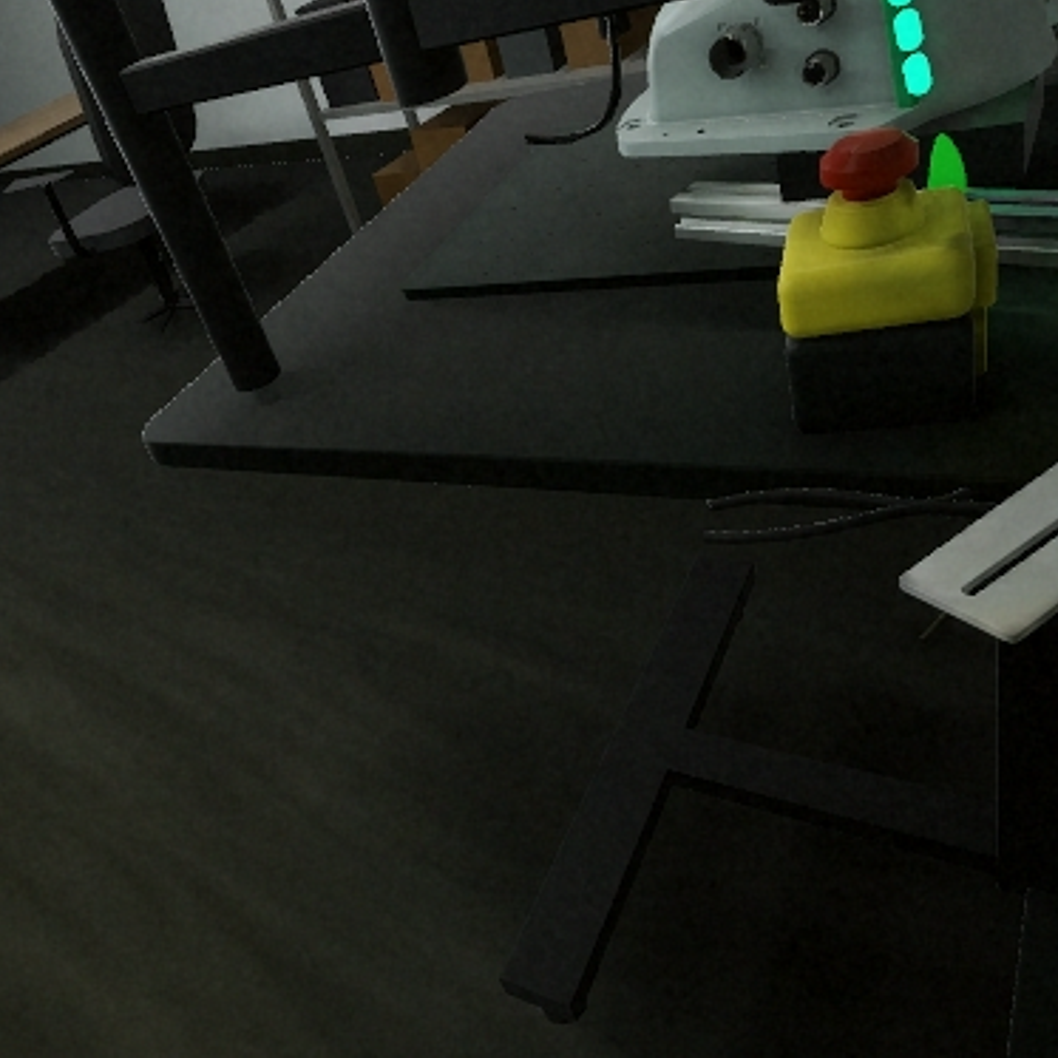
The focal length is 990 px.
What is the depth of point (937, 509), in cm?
36.5
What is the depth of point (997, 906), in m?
1.010
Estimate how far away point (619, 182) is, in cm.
69.7
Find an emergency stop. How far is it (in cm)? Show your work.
Location: (909, 341)
Edge pixels: (875, 127), (901, 425)
Apparent span = √((901 − 875)² + (425 − 127)²) = 299 px
Physical span ≈ 11.6 cm
Depth = focal length × physical span / apparent span = 990 × 11.6 / 299 = 38.4 cm
